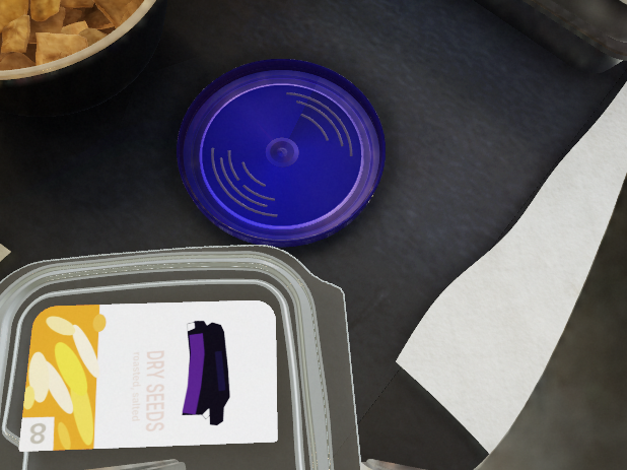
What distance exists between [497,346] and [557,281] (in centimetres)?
3.7

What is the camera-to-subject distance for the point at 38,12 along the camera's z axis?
246 mm

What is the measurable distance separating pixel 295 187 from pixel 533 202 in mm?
97

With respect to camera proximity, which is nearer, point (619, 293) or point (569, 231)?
point (619, 293)

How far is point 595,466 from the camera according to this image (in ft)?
0.091

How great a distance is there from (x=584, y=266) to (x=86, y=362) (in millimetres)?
193

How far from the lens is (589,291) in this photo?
0.028 metres

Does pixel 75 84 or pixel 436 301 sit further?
pixel 436 301

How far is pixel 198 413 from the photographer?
0.769 feet

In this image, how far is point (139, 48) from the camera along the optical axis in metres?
0.243

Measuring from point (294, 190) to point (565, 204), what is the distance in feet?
0.363

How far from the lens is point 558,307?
0.255m

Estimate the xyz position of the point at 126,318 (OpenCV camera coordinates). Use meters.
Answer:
(-0.069, 0.031, 0.246)

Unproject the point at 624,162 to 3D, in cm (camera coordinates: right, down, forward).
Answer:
(13.0, -3.0, 27.5)

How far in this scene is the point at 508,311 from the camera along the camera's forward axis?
25.4 centimetres

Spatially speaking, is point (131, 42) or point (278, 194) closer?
point (131, 42)

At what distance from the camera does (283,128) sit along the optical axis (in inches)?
11.04
